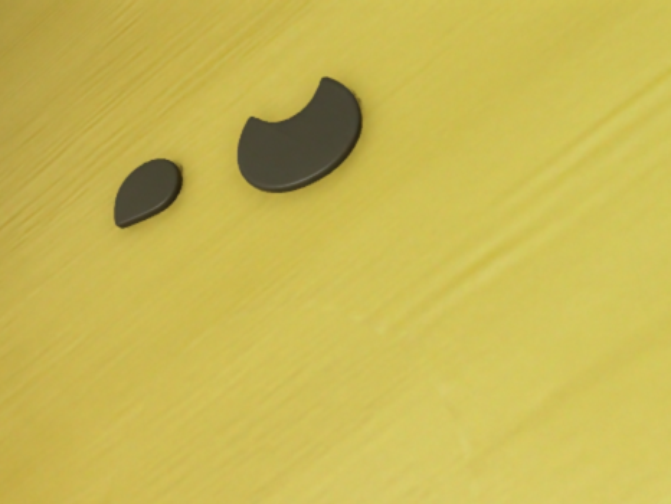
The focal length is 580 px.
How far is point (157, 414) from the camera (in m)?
0.174
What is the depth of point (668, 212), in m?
0.136
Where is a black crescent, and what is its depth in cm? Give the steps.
Location: (316, 136)
Endpoints: (240, 172), (359, 108)
Apparent size = √((359 − 240)² + (172 − 108)²) = 135 px
Physical size ≈ 4.4 cm
Distance from the camera = focal length × physical size / apparent size = 580 × 4.4 / 135 = 18.9 cm
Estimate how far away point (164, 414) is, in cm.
17.3
